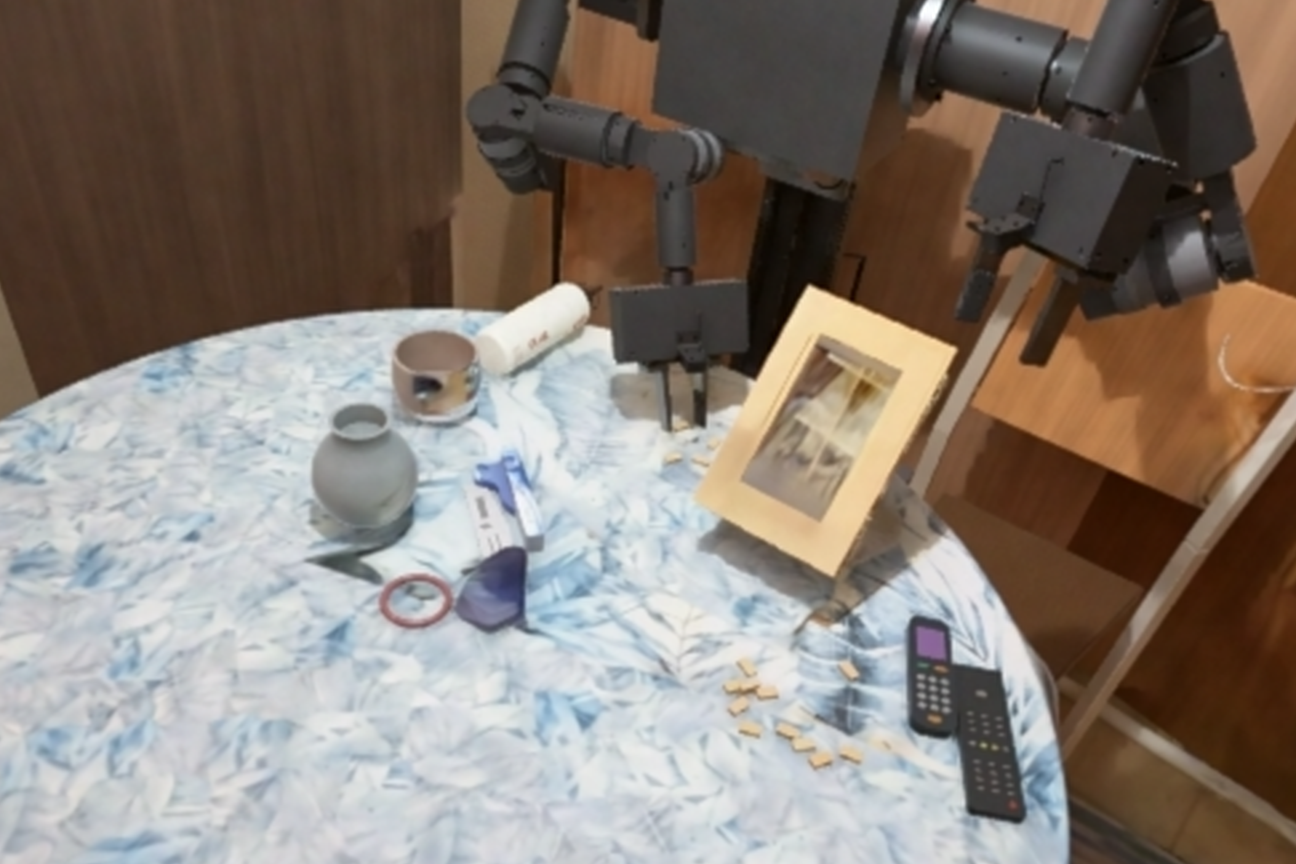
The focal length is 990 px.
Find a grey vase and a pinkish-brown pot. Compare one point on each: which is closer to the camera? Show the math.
Grey vase: at (366, 494), depth: about 95.7 cm
Pinkish-brown pot: at (436, 369), depth: about 120.9 cm
Comparison: 95.7 < 120.9
Closer to the camera: grey vase
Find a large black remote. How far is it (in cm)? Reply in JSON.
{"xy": [996, 761], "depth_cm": 87.4}
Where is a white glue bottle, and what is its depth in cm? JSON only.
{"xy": [516, 345], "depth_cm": 122.2}
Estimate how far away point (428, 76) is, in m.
1.810
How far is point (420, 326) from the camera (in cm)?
131.3
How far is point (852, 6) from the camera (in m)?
1.084
